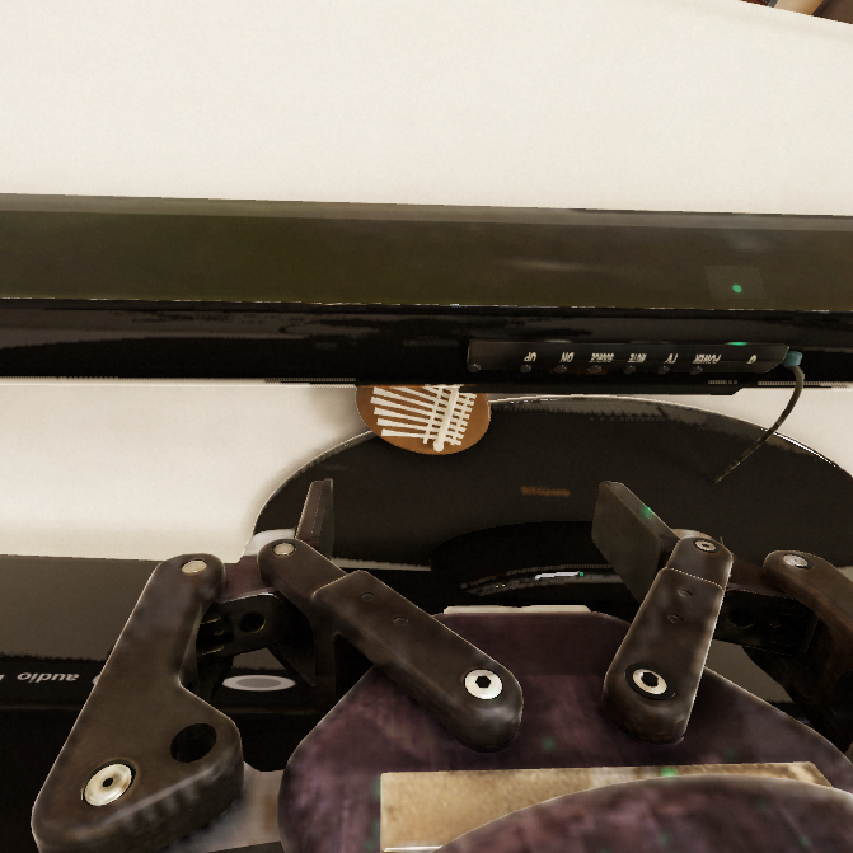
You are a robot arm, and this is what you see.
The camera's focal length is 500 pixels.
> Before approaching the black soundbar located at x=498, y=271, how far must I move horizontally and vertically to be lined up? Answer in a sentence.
Shift it 1.6 cm right and 7.2 cm up.
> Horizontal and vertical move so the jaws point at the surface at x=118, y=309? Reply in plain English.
Needs 11.5 cm left and 6.0 cm up to point at the surface at x=118, y=309.
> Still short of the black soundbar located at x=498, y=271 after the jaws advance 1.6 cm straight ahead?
Yes
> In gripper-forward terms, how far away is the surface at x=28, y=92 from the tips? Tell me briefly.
9.6 cm more.
